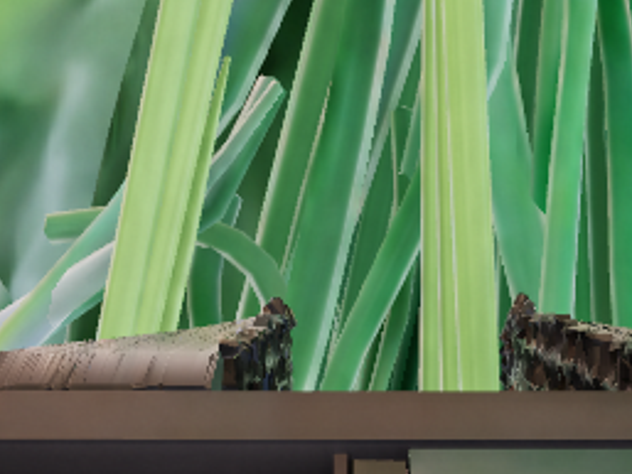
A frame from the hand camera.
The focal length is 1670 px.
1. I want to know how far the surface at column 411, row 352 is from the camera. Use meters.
0.26m
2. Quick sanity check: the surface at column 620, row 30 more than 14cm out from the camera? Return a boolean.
True
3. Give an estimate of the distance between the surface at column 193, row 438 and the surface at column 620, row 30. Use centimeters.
15cm
